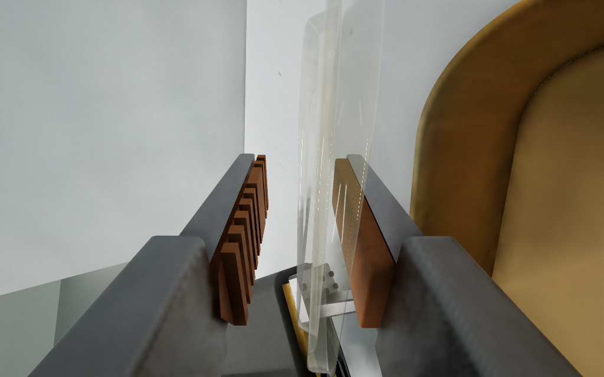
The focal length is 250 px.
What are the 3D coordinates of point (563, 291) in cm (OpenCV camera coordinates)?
(8.5, 3.4, 8.2)

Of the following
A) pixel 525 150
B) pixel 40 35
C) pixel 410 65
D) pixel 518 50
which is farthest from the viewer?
pixel 40 35

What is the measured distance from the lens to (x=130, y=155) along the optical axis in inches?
17.22

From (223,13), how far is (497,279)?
0.391 meters

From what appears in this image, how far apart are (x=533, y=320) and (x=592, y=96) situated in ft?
0.253

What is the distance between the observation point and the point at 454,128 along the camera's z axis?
0.262ft

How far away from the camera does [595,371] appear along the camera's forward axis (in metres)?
0.079

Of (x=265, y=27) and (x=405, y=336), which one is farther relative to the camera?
(x=265, y=27)

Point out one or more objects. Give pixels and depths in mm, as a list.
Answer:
- clear takeout box lid [321,215]: 42 mm

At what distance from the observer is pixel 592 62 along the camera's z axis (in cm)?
6.7

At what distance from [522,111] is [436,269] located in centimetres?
8.9

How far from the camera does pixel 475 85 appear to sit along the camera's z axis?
7.2cm

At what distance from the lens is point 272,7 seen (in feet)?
0.843

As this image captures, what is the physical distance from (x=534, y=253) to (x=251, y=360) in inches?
6.01

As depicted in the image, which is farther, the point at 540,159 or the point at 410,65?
the point at 410,65

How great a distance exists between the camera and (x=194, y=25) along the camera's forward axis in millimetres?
324

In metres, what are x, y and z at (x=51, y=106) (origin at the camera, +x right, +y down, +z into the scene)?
(-0.333, -0.108, 0.334)

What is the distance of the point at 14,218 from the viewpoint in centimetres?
44.5
